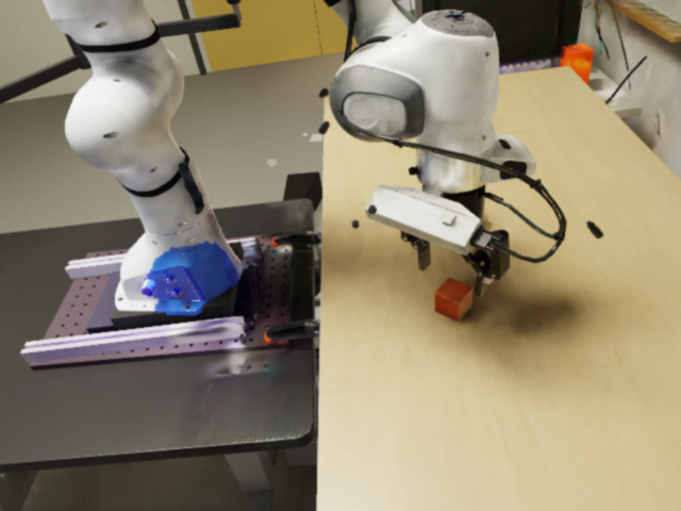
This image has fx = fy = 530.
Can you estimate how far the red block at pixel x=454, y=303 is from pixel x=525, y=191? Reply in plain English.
Straight-line distance, pixel x=525, y=191 to the red block at pixel x=454, y=303: 0.356 m.

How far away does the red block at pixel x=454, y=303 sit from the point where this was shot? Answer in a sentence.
The camera sees the red block at pixel x=454, y=303 at a depth of 0.725 m.

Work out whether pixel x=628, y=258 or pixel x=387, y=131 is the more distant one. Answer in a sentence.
Of pixel x=628, y=258 and pixel x=387, y=131, the more distant from the viewpoint is pixel x=628, y=258.

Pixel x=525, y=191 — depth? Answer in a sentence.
The camera is separated from pixel x=525, y=191 by 0.967 m.

